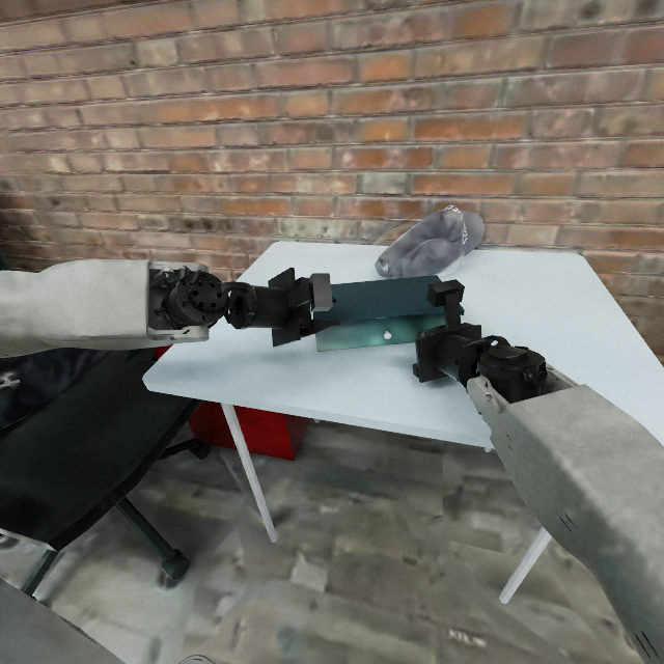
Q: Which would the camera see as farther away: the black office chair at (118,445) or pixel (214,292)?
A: The black office chair at (118,445).
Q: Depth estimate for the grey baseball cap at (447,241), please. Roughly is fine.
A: ~30 inches.
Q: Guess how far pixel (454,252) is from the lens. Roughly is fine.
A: ~30 inches.
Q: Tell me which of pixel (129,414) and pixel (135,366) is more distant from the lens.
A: Pixel (135,366).
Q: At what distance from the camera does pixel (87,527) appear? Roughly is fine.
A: ~29 inches.
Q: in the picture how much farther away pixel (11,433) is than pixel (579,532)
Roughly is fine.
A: ~24 inches.
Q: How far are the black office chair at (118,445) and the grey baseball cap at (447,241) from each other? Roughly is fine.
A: ~36 inches.
